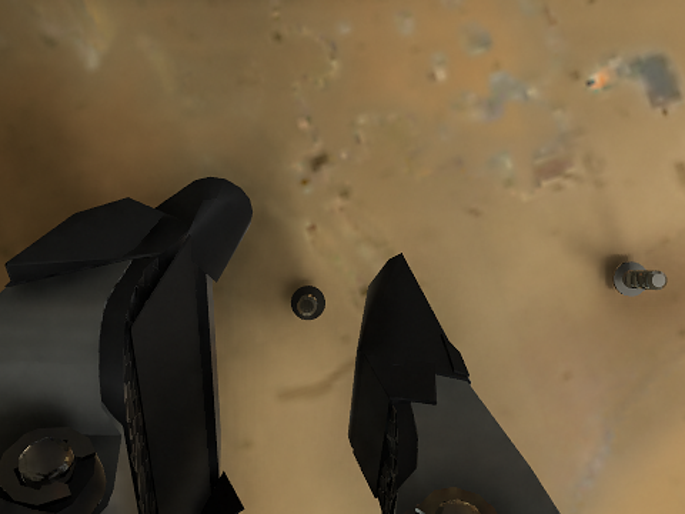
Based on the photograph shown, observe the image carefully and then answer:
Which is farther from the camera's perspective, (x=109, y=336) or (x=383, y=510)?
(x=383, y=510)

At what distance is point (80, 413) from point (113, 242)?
0.064 ft

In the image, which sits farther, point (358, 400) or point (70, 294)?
point (358, 400)

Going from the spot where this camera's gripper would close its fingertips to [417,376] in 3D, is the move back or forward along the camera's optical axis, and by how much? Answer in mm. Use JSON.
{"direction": "back", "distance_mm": 25}

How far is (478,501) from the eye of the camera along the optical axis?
3.28 inches

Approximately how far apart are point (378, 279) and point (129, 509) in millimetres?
52

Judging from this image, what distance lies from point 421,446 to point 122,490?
0.118ft

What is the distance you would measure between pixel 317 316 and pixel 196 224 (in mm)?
60

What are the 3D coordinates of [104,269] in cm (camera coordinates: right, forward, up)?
(-2.7, 8.9, -0.1)

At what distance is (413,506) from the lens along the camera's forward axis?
0.09 meters

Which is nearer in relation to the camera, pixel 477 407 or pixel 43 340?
pixel 43 340

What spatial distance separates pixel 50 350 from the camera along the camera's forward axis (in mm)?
82

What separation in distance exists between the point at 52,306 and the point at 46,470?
1.9cm

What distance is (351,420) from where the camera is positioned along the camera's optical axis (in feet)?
0.40

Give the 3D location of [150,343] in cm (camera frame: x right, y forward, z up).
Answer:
(-2.2, 9.1, -1.0)

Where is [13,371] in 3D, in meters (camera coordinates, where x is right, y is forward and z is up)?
(-0.034, 0.082, -0.012)

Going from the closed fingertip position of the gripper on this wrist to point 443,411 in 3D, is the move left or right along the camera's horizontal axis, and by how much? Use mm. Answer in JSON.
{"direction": "right", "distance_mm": 19}

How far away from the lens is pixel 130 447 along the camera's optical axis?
88 millimetres

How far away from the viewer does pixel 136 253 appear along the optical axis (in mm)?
90

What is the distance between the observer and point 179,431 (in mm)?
107

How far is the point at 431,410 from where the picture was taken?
4.06 inches

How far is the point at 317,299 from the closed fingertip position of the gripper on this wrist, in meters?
0.02

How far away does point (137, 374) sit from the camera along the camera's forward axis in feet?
0.29

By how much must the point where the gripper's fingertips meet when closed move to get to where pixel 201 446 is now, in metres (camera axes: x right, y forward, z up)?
(-0.014, -0.014, -0.022)
